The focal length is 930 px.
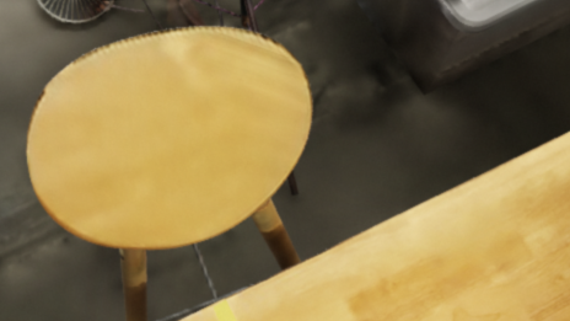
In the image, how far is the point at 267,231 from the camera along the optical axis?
5.015ft

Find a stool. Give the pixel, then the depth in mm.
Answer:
(209, 154), 1351 mm

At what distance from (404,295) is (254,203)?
24.6 cm

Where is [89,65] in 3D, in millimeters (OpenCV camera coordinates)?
(-297, -143, 1401)

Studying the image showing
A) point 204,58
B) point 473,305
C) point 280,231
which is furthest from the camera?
point 280,231

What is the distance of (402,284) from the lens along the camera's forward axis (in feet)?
4.341

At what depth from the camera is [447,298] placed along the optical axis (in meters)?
1.319

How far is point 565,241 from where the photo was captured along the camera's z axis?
135.1 centimetres

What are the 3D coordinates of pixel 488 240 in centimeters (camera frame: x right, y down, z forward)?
(29.0, 11.4, 134.8)

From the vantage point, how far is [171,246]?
1301mm

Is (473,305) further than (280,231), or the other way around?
(280,231)

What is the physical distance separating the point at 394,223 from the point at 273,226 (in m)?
0.243

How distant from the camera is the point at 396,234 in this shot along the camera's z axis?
1.347 m

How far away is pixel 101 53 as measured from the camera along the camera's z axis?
55.58 inches

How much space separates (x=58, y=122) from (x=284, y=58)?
343 mm

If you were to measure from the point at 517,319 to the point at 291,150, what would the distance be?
39.1cm

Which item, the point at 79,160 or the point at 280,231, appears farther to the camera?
the point at 280,231

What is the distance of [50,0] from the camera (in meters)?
2.285
